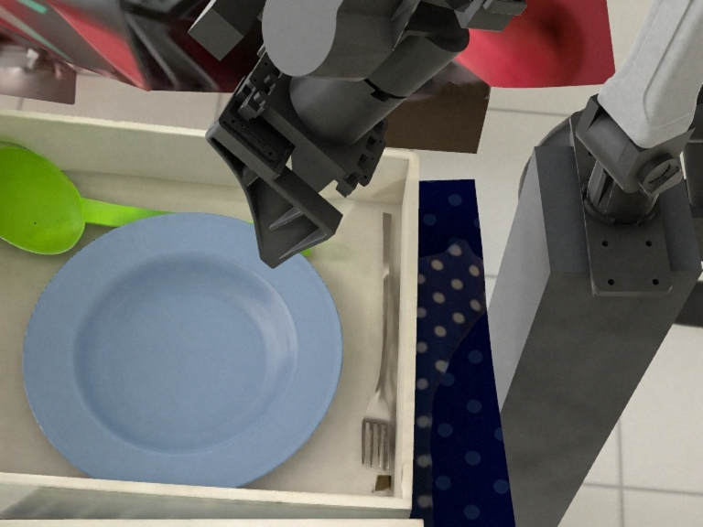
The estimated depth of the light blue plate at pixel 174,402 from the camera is 1022 mm.
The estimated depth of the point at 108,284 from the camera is 1049 mm.
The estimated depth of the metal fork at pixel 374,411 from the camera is 1027 mm.
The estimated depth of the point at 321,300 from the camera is 1043 mm.
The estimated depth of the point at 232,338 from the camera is 1053 mm.
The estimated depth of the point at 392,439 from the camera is 1018 mm.
